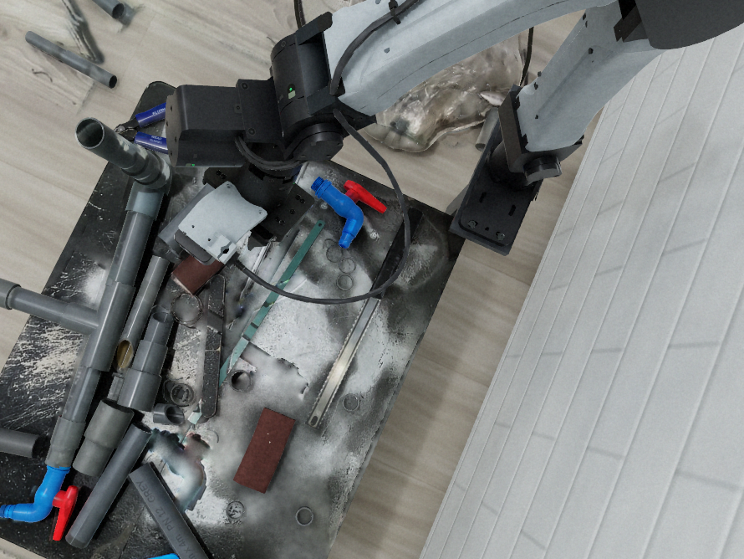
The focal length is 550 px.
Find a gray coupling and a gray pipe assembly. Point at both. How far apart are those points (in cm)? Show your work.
Gray coupling: pixel (109, 422), depth ≈ 64.2 cm
Gray pipe assembly: pixel (160, 327), depth ≈ 66.6 cm
Offset across the image ≈ 12.1 cm
Depth offset = 66.6 − 64.2 = 2.4 cm
Straight-line distance = √(offset across the image² + depth offset²) = √(12.1² + 2.4²) = 12.3 cm
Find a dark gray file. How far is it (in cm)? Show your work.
Location: (215, 320)
Edges: (208, 417), (219, 274)
Size in the image = √((219 − 208)² + (417 − 274)²) = 143 px
Physical size ≈ 17.8 cm
Depth = focal length × physical size ÷ size in the image = 550 × 17.8 ÷ 143 = 68.5 cm
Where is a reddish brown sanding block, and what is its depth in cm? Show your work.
Location: (271, 438)
Edges: (248, 487), (280, 413)
Size in the image = √((280 − 248)² + (487 − 413)²) = 81 px
Physical size ≈ 9.5 cm
Depth = focal length × physical size ÷ size in the image = 550 × 9.5 ÷ 81 = 64.5 cm
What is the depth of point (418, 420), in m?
0.953
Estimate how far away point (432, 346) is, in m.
0.966
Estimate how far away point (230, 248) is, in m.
0.504
